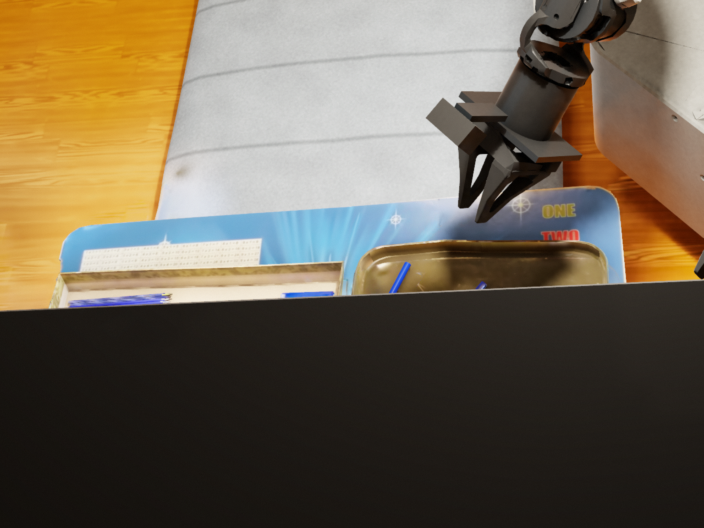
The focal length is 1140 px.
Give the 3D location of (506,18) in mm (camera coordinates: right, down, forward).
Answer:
(213, -338, 1567)

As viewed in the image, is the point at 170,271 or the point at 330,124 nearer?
the point at 170,271

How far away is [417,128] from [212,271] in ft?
1.360

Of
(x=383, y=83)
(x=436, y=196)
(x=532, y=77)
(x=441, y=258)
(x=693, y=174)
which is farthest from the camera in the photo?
(x=383, y=83)

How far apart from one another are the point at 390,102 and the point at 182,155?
0.960ft

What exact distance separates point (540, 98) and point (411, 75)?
587mm

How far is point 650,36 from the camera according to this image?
1.267 meters

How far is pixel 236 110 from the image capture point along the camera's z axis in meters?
1.568

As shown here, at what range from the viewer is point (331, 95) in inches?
60.78

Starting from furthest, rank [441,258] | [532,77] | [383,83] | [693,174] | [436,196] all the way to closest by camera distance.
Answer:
[383,83], [436,196], [693,174], [441,258], [532,77]

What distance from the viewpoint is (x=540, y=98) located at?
0.965m

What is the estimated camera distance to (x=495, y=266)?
1157 millimetres

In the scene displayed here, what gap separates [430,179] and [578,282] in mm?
362

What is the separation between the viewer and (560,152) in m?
0.988

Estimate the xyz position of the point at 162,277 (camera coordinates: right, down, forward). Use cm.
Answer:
(-20.2, 1.4, 121.3)

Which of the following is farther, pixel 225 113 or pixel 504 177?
pixel 225 113

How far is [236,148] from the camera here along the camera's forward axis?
1.530m

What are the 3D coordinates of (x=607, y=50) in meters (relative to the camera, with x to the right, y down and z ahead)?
(0.284, -0.238, 1.269)

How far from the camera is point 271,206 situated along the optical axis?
1.472 m

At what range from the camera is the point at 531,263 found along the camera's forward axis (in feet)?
3.773

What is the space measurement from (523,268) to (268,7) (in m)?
0.701

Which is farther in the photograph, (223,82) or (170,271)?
(223,82)

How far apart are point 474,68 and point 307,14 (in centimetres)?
27.1
